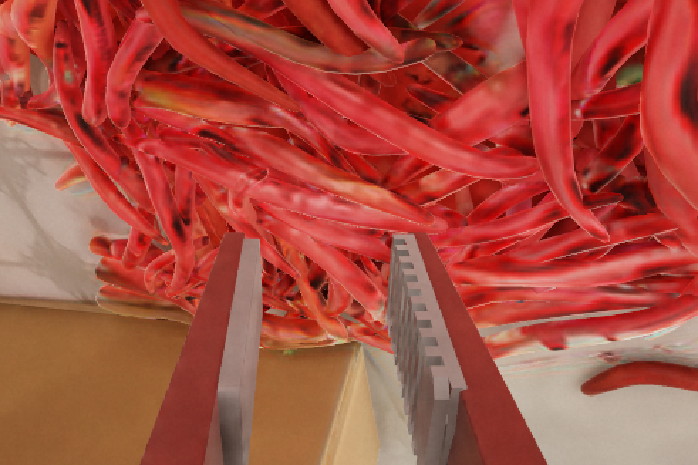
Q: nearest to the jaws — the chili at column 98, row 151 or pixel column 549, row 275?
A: pixel column 549, row 275
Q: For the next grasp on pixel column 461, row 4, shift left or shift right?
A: right
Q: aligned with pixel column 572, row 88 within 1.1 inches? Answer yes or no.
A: no
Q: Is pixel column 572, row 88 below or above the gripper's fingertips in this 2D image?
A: above
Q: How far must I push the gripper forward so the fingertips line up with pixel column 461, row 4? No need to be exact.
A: approx. 3 inches
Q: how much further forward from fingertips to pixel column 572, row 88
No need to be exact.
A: approx. 2 inches
